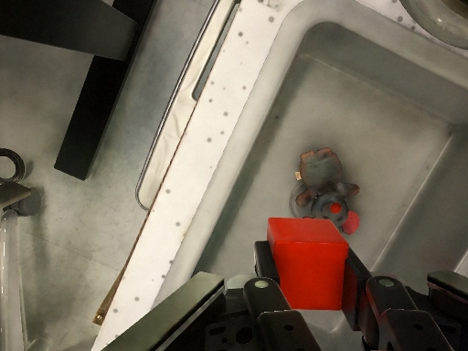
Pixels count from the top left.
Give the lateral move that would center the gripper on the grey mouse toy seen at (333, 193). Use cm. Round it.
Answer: Right: 5 centimeters
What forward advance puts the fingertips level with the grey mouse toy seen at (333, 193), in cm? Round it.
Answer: 13 centimeters
